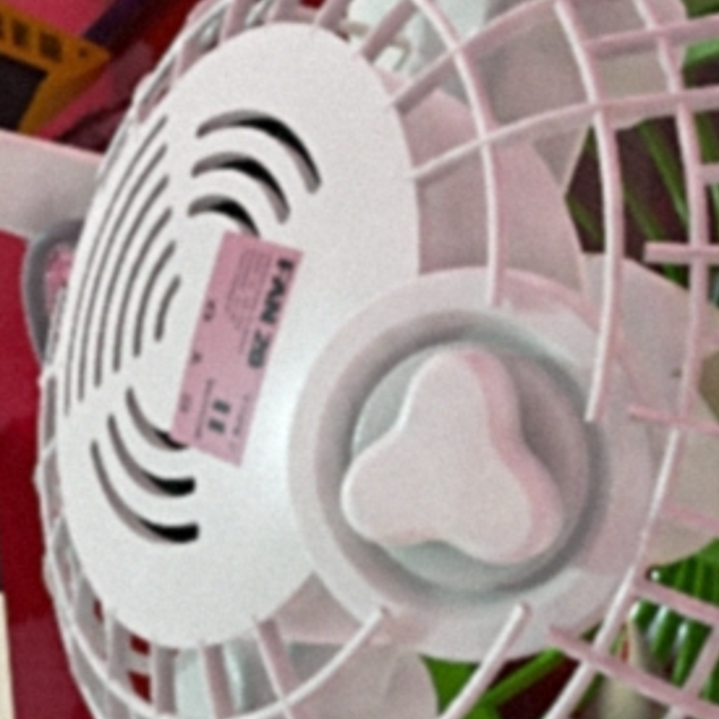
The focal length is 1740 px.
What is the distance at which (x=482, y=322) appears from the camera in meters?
0.24

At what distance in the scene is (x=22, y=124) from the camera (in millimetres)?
576

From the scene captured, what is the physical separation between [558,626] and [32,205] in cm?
17.9

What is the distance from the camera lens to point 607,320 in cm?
23.0

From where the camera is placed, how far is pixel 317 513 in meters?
0.25

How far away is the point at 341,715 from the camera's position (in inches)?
12.12

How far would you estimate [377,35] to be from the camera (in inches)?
10.44

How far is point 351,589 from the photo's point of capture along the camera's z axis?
0.25 m

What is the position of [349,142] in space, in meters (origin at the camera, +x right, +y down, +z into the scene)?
(-0.002, -0.032, 0.260)

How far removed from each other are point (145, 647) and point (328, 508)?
0.967ft

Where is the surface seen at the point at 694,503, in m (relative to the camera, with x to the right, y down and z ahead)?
(0.061, 0.026, 0.317)

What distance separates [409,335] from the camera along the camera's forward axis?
247 millimetres
